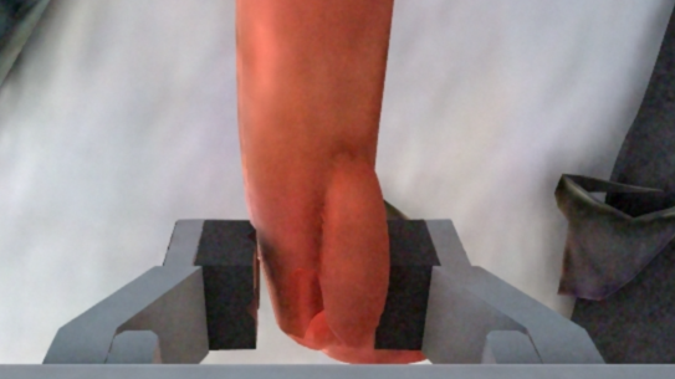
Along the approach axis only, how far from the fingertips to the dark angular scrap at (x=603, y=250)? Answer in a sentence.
The forward offset of the dark angular scrap at (x=603, y=250) from the gripper's fingertips along the tool axis is 5.2 centimeters.

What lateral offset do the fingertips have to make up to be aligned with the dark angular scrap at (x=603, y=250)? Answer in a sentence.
The lateral move that lines the hand up with the dark angular scrap at (x=603, y=250) is 8.6 centimeters to the right.

